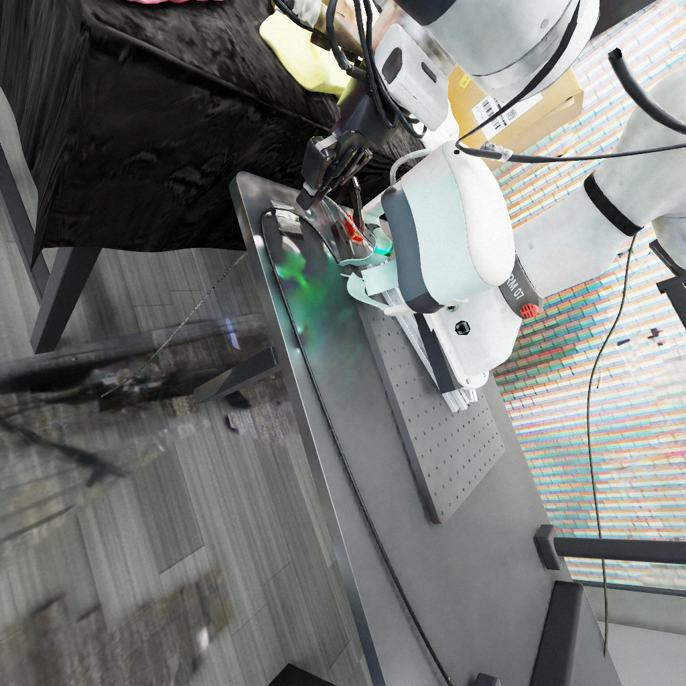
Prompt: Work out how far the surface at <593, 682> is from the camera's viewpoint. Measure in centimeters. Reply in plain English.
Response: 52.7 centimetres from the camera.

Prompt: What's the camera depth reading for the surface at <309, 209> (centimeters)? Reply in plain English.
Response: It's about 48.6 centimetres away.

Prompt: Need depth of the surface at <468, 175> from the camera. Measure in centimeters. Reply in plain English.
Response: 31.5 centimetres from the camera.

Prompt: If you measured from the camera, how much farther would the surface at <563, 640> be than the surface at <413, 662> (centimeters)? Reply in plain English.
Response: Around 18.4 centimetres, I think.

